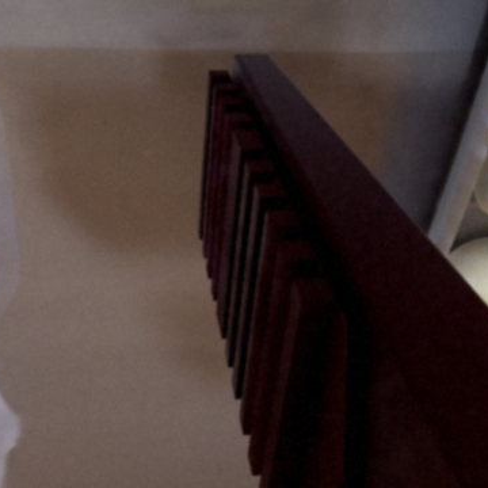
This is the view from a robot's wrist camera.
To be in line with the point at (79,106), the fingertips should slide 1.0 centimetres left.
The forward offset of the point at (90,12) from the gripper's fingertips along the approach axis is 14.8 centimetres.
The off-center distance of the point at (221,61) from the gripper centerline is 3.9 centimetres right.
